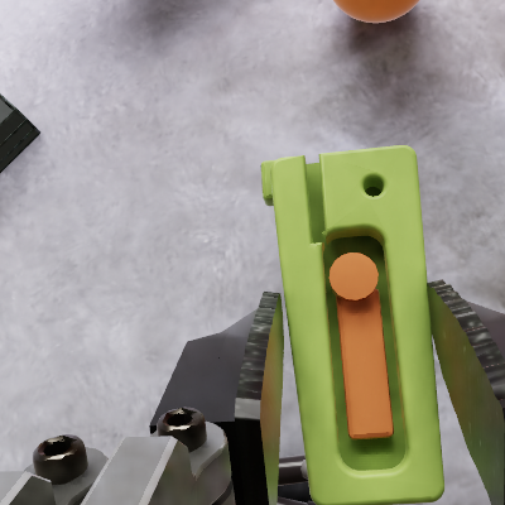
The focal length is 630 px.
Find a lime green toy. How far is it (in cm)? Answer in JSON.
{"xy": [325, 219], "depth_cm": 13.3}
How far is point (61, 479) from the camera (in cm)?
6.6
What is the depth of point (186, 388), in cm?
8.8
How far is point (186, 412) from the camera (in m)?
0.073
